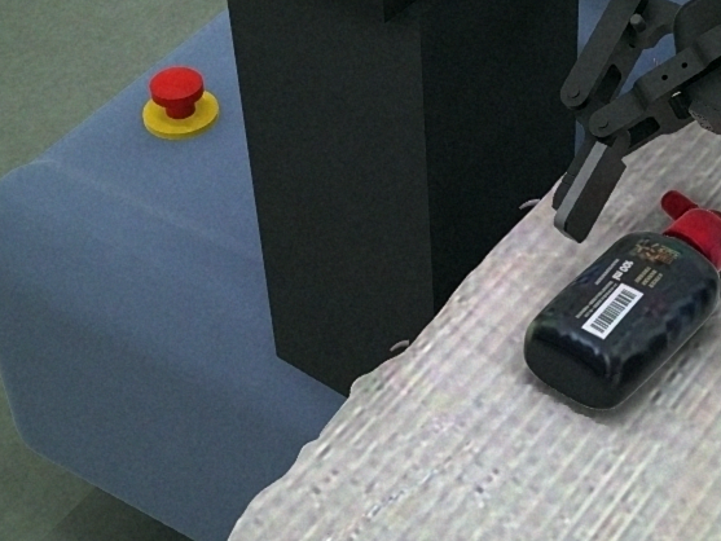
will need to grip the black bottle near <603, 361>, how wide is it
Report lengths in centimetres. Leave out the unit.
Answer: 4.9
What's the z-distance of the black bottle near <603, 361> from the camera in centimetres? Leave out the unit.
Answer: 63.9
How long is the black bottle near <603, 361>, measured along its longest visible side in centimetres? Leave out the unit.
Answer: 8.1
